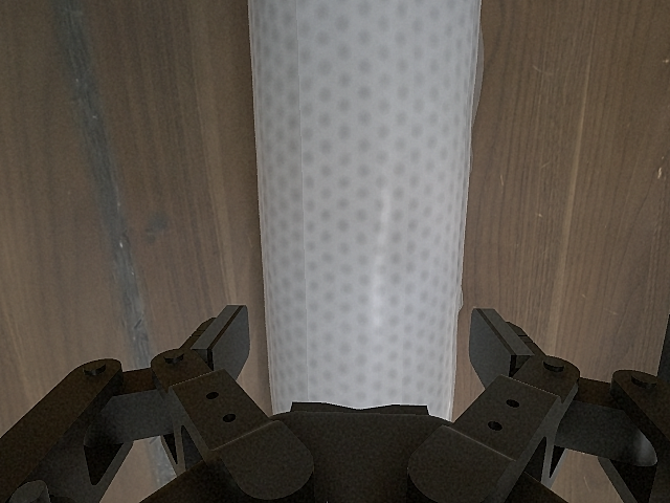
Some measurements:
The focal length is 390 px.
<question>Advance the TCP 30 cm along its approach direction: would it remain short of the spot at pixel (232, 257)? Reply YES or NO.</question>
<answer>NO</answer>
<question>Advance the TCP 30 cm along its approach direction: would it remain short of the spot at pixel (155, 447)? Reply YES or NO.</question>
<answer>NO</answer>
<question>Advance the TCP 20 cm along its approach direction: would it remain short of the spot at pixel (65, 258)? Reply YES or NO.</question>
<answer>NO</answer>
<question>sideways and vertical correction to aim the gripper at the spot at pixel (155, 447)? In cm, please.</question>
<answer>17.6 cm left, then 18.7 cm down</answer>
<question>Is the spot at pixel (232, 257) on the gripper's right or left side?</question>
<answer>left</answer>
